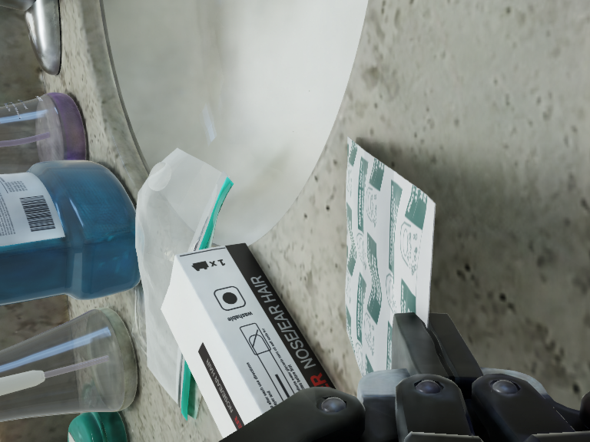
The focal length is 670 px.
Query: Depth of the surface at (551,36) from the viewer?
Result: 20.3 cm
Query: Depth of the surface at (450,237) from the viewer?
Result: 24.5 cm
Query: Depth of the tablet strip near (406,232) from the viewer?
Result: 17.0 cm
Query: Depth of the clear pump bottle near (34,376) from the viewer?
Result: 48.2 cm
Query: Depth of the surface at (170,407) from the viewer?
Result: 47.5 cm
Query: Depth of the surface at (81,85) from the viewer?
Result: 53.8 cm
